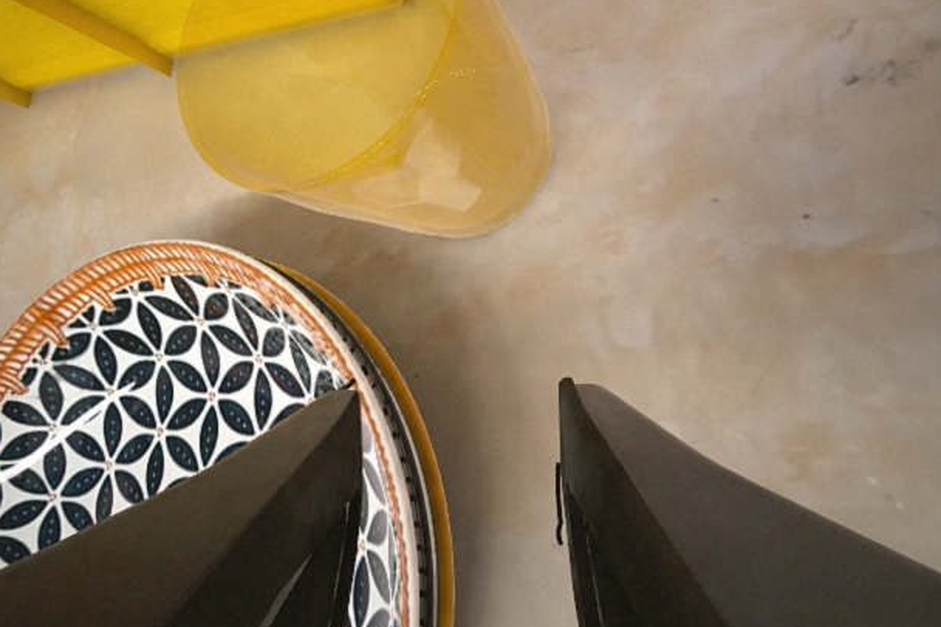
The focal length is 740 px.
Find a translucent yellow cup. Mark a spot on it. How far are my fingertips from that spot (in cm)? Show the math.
Where the fingertips would meet: at (453, 437), depth ≈ 9.6 cm
Translucent yellow cup: at (350, 0), depth ≈ 22.4 cm
Forward = object depth - fingertip depth = 22.4 - 9.6 = 12.8 cm
Right of the fingertips ≈ -3.3 cm
Down from the fingertips ≈ -10.3 cm
Distance = √(forward² + right² + down²) = √(12.8² + (-3.3)² + (-10.3)²) = 16.8 cm
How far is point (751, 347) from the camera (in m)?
0.20
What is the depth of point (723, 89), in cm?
22.0
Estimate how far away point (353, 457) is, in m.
0.08
